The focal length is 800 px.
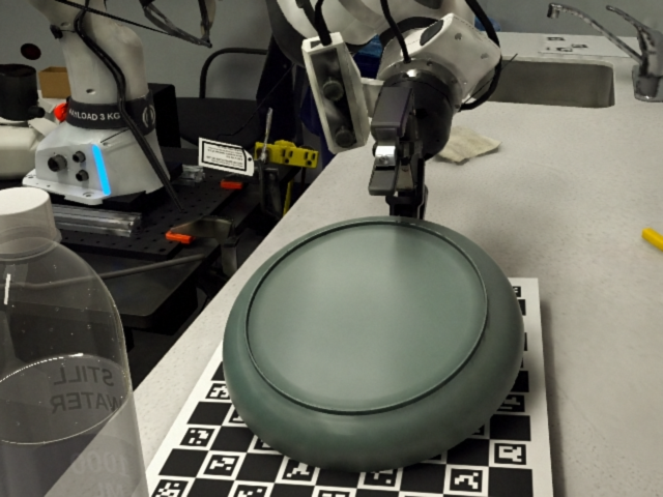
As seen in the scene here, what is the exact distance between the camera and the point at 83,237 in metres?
1.140

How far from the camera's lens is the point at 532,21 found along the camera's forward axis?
242.3 centimetres

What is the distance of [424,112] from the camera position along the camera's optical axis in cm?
73.3

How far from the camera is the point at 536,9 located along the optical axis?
94.52 inches

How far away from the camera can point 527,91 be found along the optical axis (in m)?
1.833

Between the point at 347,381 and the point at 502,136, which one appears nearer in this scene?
the point at 347,381

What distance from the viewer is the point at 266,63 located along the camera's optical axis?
250.4cm

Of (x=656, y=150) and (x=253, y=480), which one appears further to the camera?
(x=656, y=150)

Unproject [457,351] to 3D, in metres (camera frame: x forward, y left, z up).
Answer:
(0.590, -0.093, -0.076)

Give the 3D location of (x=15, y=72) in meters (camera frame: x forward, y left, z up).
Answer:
(0.637, 0.253, 0.140)

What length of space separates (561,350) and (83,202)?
741 mm

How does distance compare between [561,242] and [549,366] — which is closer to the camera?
[549,366]

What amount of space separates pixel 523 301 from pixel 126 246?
583 millimetres

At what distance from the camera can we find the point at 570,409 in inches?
26.21

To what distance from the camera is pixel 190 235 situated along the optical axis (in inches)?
44.13

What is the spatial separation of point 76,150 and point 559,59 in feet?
3.622

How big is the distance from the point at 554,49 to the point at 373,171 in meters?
1.333
